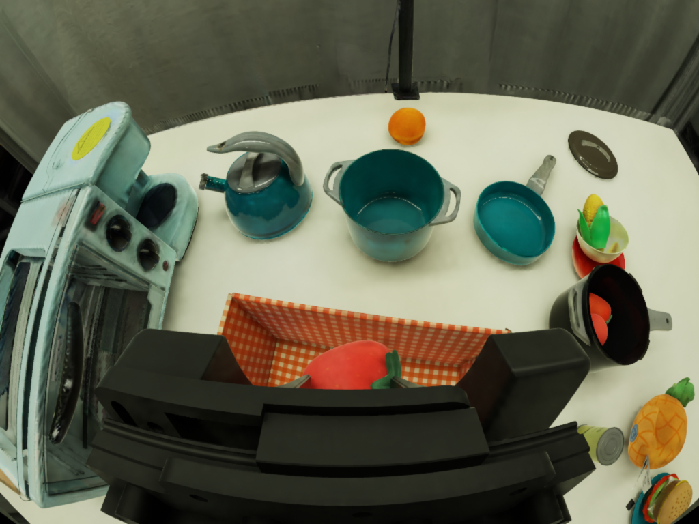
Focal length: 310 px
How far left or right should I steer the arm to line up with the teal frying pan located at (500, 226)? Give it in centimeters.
Right 20 cm
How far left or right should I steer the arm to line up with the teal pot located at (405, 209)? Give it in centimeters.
Right 8 cm
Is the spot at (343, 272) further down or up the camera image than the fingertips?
Up
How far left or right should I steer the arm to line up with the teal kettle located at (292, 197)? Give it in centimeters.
Left 7 cm
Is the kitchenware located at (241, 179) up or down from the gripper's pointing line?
Up
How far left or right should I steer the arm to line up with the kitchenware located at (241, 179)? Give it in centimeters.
Left 13 cm
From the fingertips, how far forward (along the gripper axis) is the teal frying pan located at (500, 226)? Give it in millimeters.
Roughly 246 mm
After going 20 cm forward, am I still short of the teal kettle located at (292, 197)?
Yes
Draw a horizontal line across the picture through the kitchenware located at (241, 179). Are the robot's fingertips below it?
Yes
